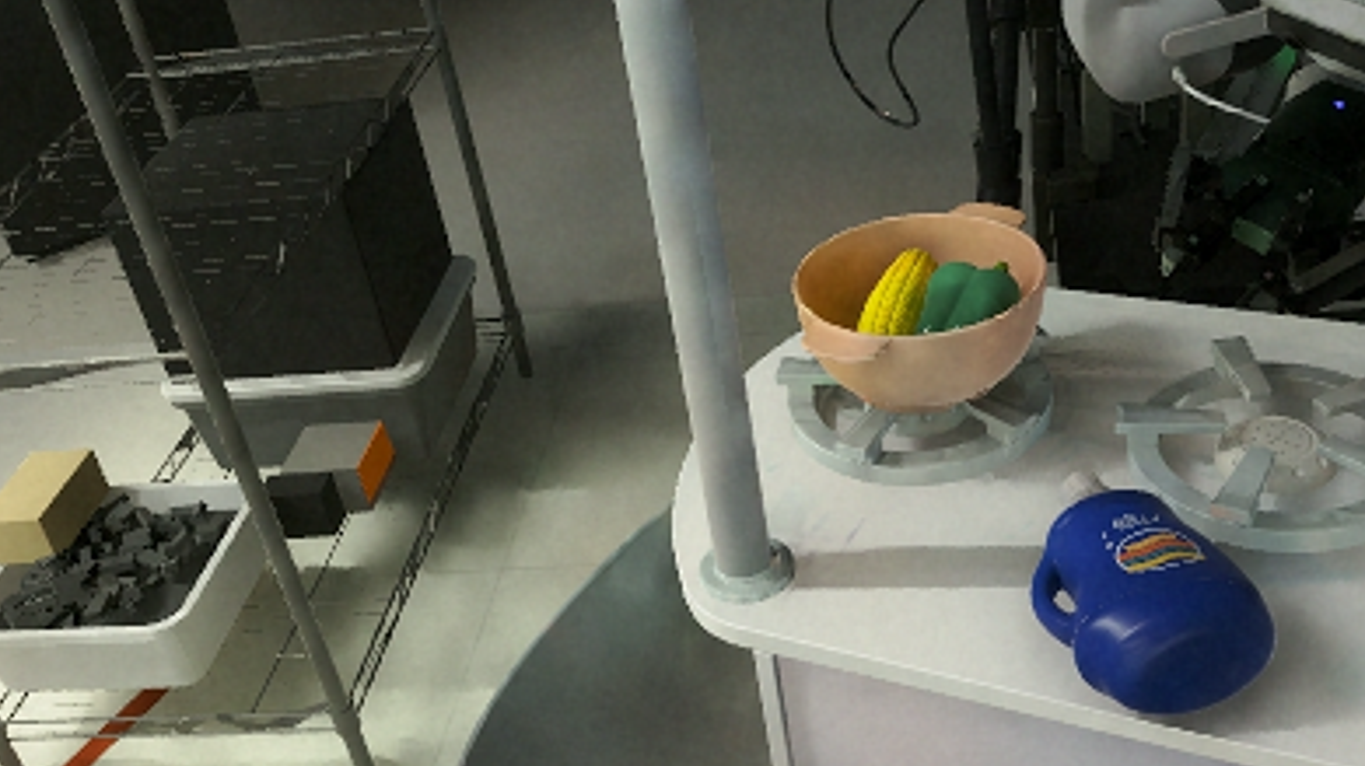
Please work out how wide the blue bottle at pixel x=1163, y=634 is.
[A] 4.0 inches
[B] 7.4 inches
A
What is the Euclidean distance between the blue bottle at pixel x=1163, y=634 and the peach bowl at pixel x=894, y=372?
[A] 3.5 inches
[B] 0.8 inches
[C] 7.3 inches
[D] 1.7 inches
C
